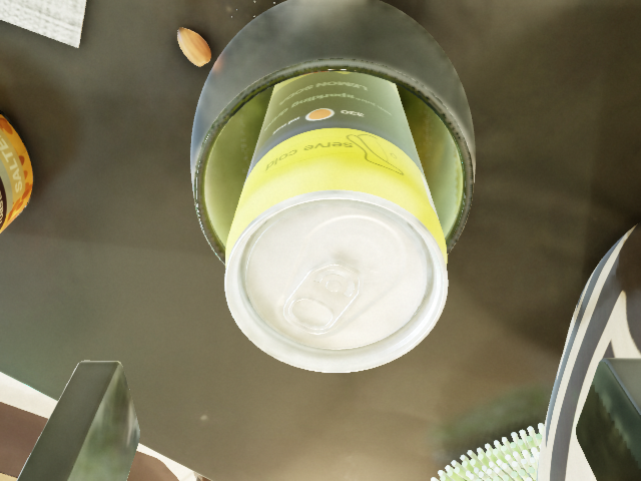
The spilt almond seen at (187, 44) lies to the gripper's left.
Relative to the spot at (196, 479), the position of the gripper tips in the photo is higher.
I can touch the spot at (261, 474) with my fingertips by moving 5.2 cm to the left, 29.1 cm down and 17.9 cm forward.
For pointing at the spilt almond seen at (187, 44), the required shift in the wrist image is up.
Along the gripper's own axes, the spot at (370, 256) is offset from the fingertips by 0.4 cm to the right, 0.7 cm up and 2.5 cm forward.
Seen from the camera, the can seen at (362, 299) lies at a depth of 13.9 cm.
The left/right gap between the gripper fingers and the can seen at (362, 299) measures 0.3 cm to the right.
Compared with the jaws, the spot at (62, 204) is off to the left.
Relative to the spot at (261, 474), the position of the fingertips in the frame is higher.
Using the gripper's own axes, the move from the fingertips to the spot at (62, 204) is 14.7 cm to the left, 6.0 cm down and 17.9 cm forward.
